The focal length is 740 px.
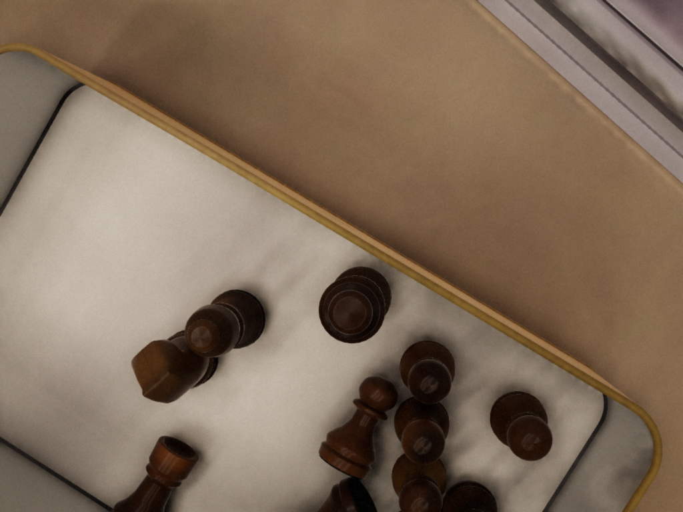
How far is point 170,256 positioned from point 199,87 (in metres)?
0.053

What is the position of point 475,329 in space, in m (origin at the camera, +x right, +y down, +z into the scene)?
(0.040, 0.022, 0.220)

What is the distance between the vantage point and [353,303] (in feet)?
0.571

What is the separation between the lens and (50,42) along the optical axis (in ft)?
0.764

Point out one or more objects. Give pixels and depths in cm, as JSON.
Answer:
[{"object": "brown chess knight", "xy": [173, 373], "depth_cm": 19.2}, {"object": "brown chess pawn", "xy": [417, 433], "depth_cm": 19.5}, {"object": "brown chess bishop", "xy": [245, 319], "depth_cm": 21.2}, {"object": "brown chess rook", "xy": [153, 497], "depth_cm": 21.7}]

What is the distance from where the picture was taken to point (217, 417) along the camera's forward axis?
227mm

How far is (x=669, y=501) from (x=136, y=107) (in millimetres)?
188

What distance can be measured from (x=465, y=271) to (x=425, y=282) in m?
0.054

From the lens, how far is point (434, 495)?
19.6 centimetres

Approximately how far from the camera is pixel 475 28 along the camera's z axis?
221 millimetres

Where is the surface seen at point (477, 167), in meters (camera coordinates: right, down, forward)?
(0.041, -0.027, 0.223)

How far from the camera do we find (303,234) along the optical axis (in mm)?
223

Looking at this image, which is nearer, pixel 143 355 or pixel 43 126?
pixel 143 355

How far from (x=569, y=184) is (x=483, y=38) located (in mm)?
50

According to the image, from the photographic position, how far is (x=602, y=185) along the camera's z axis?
0.220 m

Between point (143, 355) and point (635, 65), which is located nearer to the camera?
point (143, 355)

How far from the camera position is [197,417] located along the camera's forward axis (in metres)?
0.228

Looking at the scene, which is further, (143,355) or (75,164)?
(75,164)
